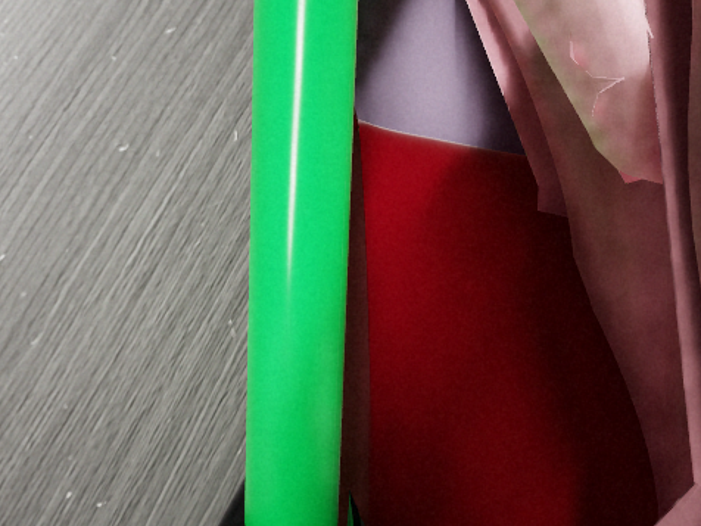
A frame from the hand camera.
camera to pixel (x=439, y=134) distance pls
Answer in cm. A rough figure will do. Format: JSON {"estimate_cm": 14}
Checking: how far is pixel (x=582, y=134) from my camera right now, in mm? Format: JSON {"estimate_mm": 86}
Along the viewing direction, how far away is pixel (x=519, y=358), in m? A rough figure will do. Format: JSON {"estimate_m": 0.08}
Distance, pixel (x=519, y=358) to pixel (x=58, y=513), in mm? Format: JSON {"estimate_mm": 210}
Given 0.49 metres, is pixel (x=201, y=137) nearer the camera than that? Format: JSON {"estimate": true}
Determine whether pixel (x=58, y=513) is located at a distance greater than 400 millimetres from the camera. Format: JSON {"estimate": false}
